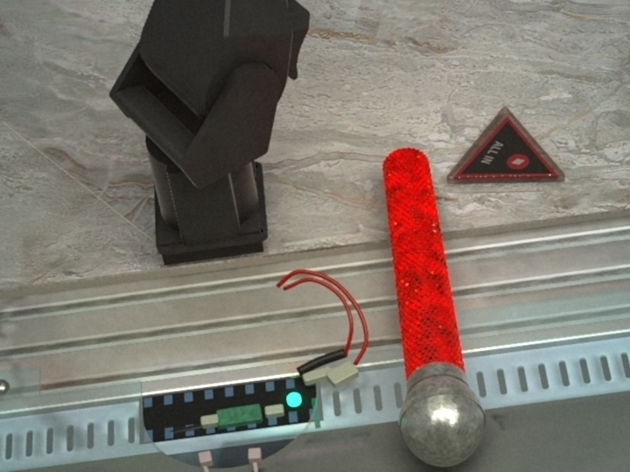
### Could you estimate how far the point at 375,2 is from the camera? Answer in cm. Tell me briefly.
137.5 cm, roughly.

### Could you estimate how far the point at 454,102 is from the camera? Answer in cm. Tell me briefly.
129.7 cm, roughly.

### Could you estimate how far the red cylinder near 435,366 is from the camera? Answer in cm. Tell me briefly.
109.2 cm, roughly.

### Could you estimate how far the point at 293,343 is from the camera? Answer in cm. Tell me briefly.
117.3 cm, roughly.

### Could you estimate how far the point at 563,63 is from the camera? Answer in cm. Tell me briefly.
131.1 cm, roughly.

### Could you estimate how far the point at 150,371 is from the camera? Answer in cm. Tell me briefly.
117.8 cm, roughly.

